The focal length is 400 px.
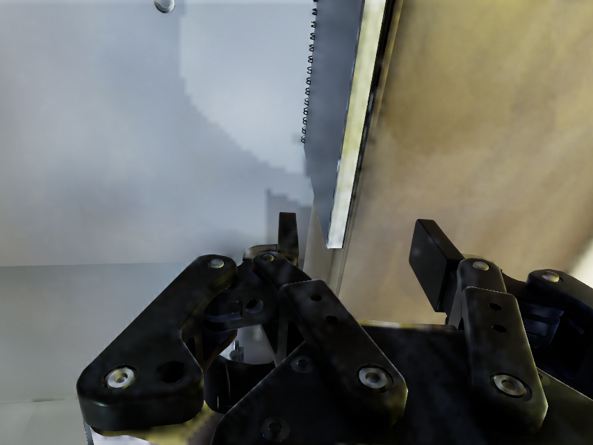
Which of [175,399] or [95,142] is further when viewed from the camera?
[95,142]

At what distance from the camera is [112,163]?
151.9 cm

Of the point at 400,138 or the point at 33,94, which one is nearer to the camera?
the point at 400,138

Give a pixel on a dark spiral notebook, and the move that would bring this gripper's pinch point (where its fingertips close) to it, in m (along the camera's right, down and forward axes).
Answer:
(334, 112), offset (-0.004, -0.066, 0.046)

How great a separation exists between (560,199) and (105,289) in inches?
77.92

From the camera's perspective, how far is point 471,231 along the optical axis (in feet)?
0.91

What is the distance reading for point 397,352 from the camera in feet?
0.30

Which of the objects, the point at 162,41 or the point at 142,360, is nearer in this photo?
the point at 142,360

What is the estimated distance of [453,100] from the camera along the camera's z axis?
0.713 ft

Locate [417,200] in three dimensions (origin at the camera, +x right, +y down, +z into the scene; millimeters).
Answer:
(76, -14, 254)

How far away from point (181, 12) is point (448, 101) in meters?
1.30

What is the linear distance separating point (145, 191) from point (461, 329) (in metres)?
1.65

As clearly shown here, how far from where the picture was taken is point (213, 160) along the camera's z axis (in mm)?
1580

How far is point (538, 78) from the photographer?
217 mm

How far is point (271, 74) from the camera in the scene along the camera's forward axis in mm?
1425

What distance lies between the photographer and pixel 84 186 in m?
1.55

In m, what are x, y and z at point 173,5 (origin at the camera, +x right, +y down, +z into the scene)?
(-0.397, -0.697, 1.254)
